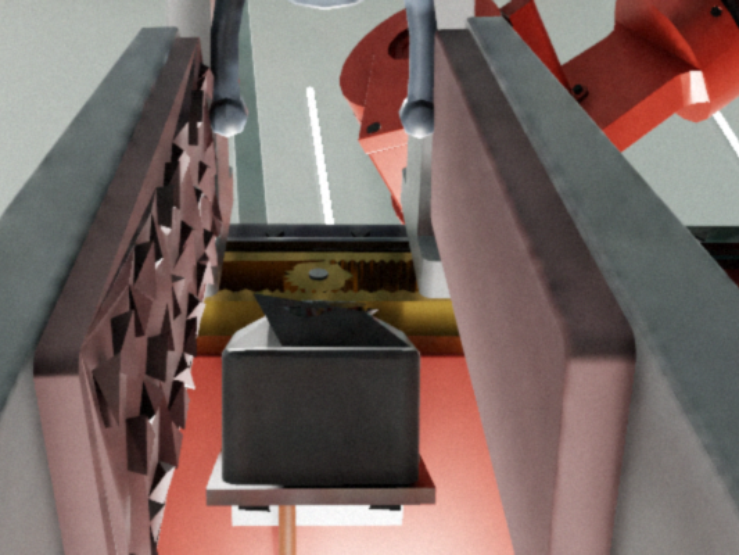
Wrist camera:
Using depth, how far is the point at (312, 318) from the point at (522, 106)?
A: 0.059 meters
B: 0.041 meters
C: 0.086 meters
A
Depth of the point at (522, 106) from the viewer?
A: 0.069 meters
B: 0.141 meters
A
What's the camera's distance to the point at (244, 203)?
A: 2.338 meters
B: 1.299 meters
C: 4.209 meters
B
Along the optical axis, what's the offset from the point at (494, 397) to the point at (312, 318)?
A: 0.028 meters
B: 0.059 meters
B
The point at (117, 151) is how far from the camera?
A: 0.063 meters
B: 0.115 meters
A
How far back from the lens is the point at (631, 261)?
A: 0.048 meters
B: 0.029 meters
C: 0.011 meters
D: 0.018 meters
A
What's the range from the camera to the point at (463, 267)?
A: 0.117 meters
B: 0.032 meters
C: 0.049 meters
D: 0.076 meters
D
